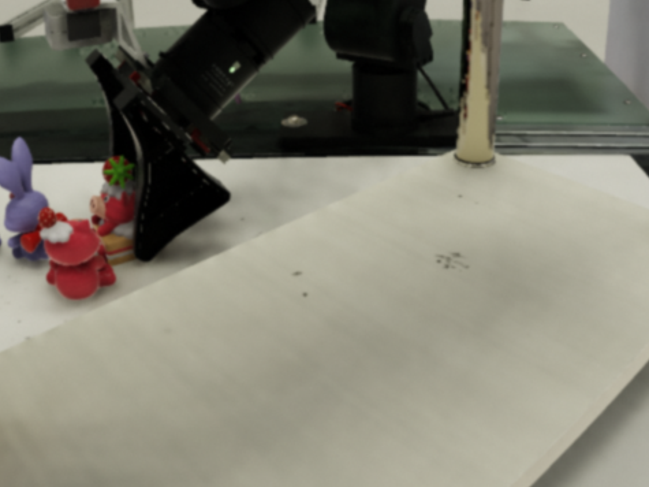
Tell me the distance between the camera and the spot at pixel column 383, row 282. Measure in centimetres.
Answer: 34.6 cm
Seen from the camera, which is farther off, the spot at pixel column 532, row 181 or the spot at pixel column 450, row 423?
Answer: The spot at pixel column 532, row 181
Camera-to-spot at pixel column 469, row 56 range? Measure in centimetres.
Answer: 42.5 cm
